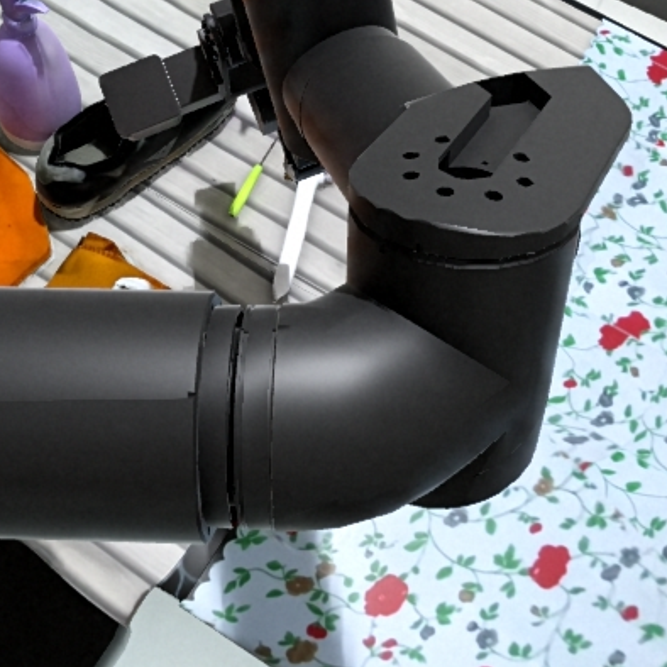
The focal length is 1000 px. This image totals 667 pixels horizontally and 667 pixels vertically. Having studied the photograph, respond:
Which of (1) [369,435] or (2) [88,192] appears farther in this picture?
(2) [88,192]

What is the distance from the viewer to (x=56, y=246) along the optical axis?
953 mm

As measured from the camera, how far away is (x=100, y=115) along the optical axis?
3.192 feet

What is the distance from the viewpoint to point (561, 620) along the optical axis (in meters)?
0.864

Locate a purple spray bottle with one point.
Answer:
(49, 87)

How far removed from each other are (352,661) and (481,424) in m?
0.557

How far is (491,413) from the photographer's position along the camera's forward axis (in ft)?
1.087

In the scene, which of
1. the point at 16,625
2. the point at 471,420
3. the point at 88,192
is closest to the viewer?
the point at 471,420

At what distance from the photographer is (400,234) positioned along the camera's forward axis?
302 mm

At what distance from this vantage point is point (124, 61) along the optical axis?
104.7 cm

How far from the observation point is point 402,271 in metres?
0.310

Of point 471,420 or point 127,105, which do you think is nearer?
point 471,420

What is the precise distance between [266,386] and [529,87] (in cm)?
16.3

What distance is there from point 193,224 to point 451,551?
0.396 meters

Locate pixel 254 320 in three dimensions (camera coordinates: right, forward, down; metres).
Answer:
(-0.025, 0.318, -0.004)

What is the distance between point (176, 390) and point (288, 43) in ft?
0.919

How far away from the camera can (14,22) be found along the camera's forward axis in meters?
0.860

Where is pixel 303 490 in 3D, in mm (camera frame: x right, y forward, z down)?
(-9, 305, 48)
